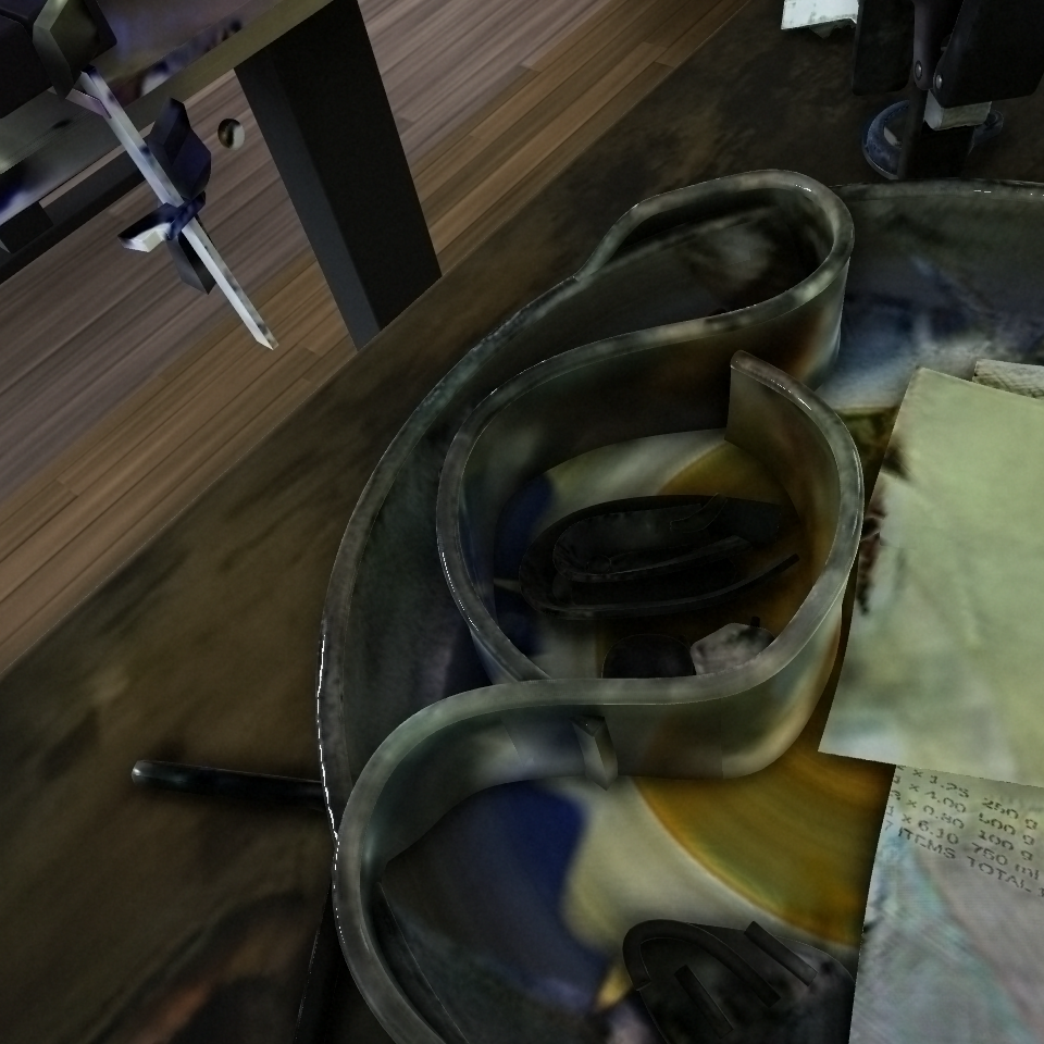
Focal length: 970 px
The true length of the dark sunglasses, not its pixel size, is 6.9 cm.
